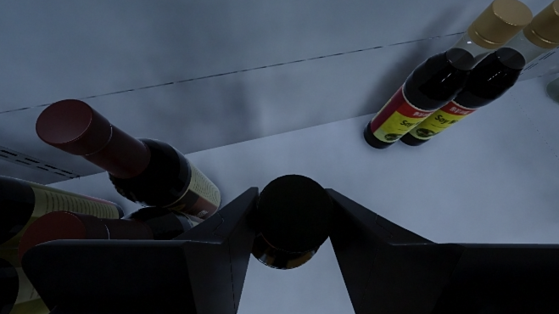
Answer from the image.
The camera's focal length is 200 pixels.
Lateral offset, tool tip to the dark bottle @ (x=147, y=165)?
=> Something like 11.6 cm left.
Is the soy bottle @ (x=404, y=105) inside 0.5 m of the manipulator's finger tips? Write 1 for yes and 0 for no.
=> 1
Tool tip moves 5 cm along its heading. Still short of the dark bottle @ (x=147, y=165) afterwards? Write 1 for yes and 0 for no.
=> 1
